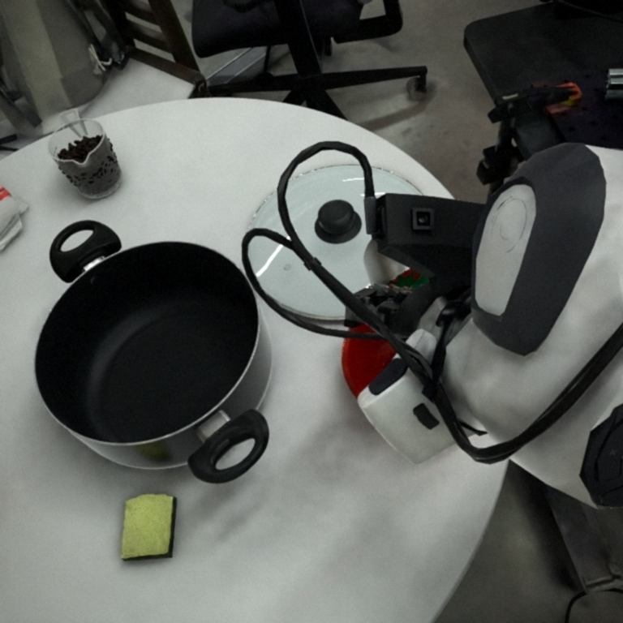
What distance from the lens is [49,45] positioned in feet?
4.169

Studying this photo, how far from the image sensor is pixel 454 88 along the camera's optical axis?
6.678 ft

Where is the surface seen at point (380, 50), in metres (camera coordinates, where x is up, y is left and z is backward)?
(0.879, -0.231, -2.185)

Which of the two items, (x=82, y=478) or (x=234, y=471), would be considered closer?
(x=234, y=471)

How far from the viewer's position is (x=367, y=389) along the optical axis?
434 millimetres

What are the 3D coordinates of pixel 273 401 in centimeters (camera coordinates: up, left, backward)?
(-10.1, 4.2, -72.8)

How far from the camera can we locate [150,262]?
2.505ft

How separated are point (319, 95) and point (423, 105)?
35.4 centimetres

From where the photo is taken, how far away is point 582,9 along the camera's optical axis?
77.3 centimetres

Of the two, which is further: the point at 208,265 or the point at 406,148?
the point at 406,148

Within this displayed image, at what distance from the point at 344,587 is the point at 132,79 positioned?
1.139m

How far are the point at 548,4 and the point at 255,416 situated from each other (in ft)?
2.247

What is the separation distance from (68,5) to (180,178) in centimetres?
60.1

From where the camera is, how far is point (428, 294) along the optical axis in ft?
1.529

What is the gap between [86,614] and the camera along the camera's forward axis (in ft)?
2.087

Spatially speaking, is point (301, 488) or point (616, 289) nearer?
point (616, 289)

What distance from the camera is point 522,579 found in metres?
1.271
